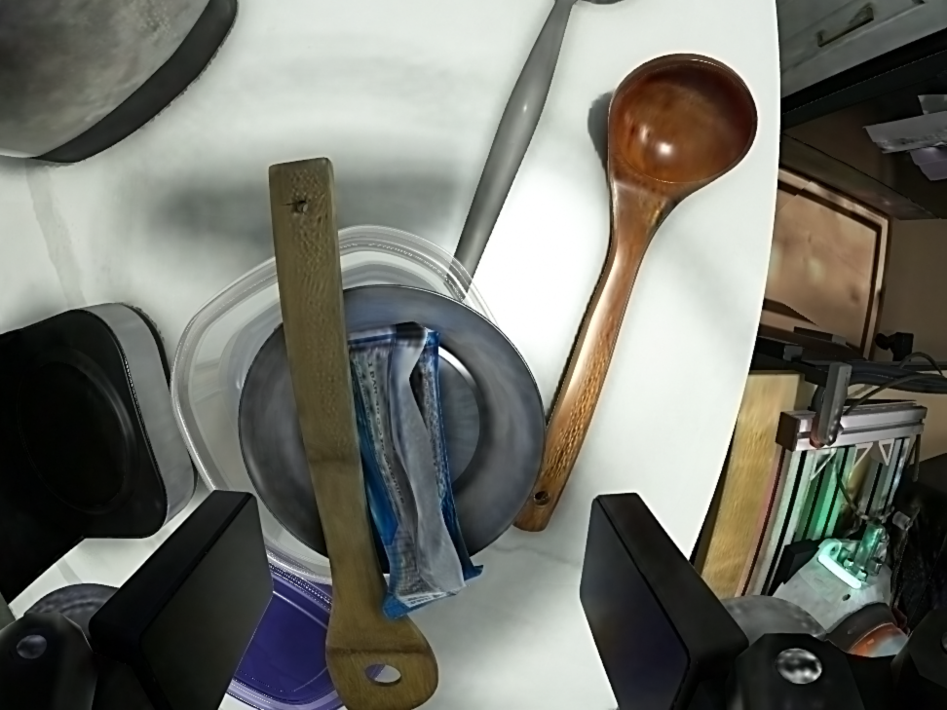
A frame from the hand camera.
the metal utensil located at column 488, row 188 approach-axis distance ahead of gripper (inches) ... 7.3
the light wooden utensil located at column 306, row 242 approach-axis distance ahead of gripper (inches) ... 4.4
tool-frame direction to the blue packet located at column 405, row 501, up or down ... down
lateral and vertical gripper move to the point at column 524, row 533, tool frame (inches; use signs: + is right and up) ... 2.0, -4.7
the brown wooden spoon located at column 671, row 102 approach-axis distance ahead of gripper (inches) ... 6.4
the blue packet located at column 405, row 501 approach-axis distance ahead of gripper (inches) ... 4.4
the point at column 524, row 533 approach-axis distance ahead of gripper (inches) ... 7.4
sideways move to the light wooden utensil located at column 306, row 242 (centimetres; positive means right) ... -5.0
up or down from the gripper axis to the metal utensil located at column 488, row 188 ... up
